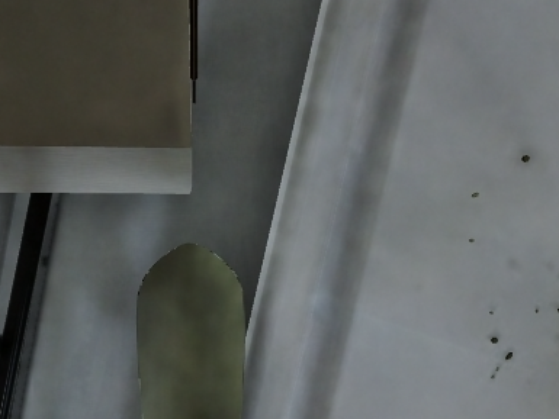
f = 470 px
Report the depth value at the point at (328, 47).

4.4 inches

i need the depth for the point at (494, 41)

4.7 inches

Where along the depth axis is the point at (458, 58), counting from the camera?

4.6 inches

